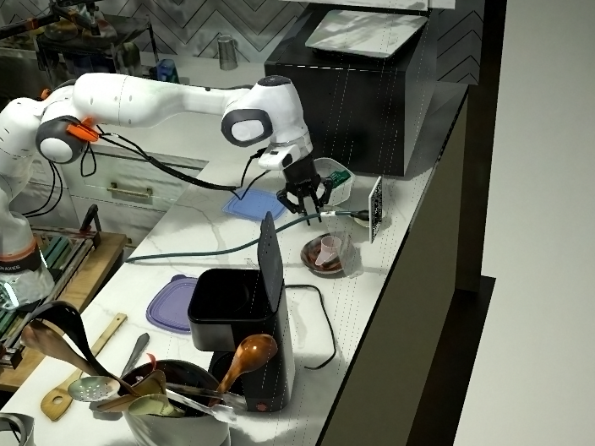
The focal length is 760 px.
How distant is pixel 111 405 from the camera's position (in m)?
1.185

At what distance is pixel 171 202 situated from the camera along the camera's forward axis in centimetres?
240.6

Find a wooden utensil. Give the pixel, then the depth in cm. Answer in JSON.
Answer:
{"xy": [45, 406], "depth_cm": 151.9}

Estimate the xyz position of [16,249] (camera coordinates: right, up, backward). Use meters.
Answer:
(-0.711, -0.067, -1.925)

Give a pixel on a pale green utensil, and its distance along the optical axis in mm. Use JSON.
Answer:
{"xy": [141, 405], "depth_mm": 1179}

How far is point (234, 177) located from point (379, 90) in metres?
0.496

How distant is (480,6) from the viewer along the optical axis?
2323 mm

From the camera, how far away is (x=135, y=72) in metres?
2.433

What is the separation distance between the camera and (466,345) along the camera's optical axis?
2.800 meters

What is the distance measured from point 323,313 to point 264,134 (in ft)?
1.365

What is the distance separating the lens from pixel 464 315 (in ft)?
9.588

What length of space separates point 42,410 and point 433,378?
1544mm

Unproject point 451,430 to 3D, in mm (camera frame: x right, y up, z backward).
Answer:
(511, -688, -2503)

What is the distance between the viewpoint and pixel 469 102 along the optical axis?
2.542 m

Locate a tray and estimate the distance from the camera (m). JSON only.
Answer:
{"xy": [334, 43], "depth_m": 1.961}

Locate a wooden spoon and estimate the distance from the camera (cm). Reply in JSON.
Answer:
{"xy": [54, 341], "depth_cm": 126.8}

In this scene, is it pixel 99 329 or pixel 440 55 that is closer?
pixel 99 329

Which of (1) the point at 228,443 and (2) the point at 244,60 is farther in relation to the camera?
(2) the point at 244,60

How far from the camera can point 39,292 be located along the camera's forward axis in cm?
201.4

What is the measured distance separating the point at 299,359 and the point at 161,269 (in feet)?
1.518

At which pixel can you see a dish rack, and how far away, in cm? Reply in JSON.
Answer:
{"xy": [128, 62], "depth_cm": 241.1}

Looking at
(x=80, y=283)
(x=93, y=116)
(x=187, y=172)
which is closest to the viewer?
(x=93, y=116)

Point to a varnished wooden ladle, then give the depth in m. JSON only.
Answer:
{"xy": [248, 357], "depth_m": 1.294}
